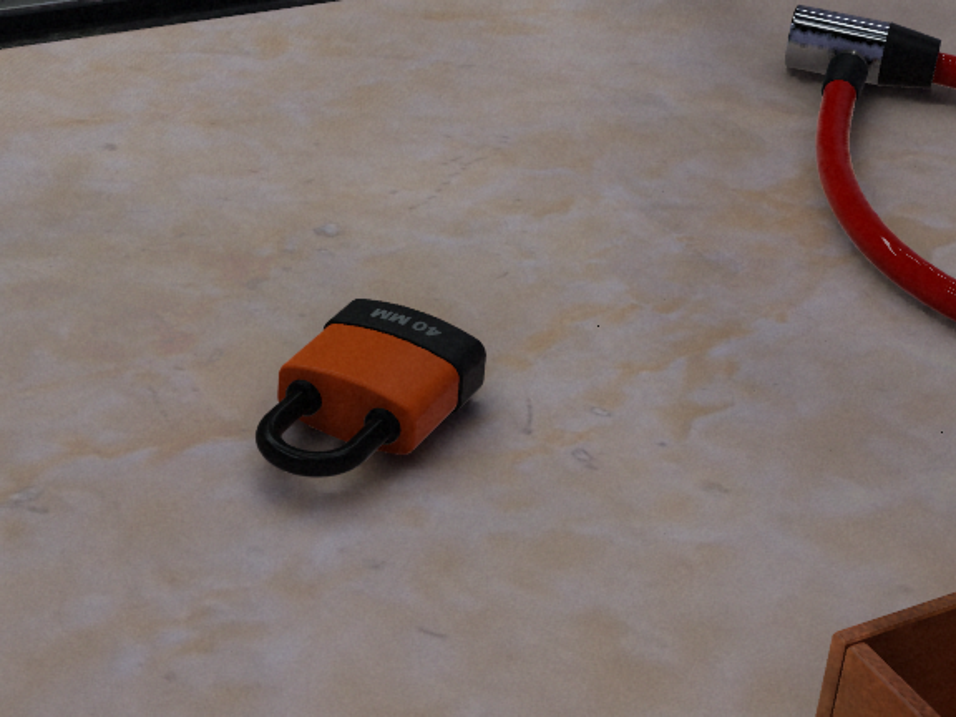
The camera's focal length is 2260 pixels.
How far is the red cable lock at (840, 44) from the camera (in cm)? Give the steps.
Physical size: about 5.9 cm
Edge pixels: (788, 33), (935, 64)
Apparent size = sqrt((935 - 788)^2 + (64 - 33)^2) = 150 px
Distance from the camera = focal length * physical size / apparent size = 2260 * 5.9 / 150 = 88.9 cm
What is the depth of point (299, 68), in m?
0.845
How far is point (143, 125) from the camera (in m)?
0.793
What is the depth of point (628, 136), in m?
0.830
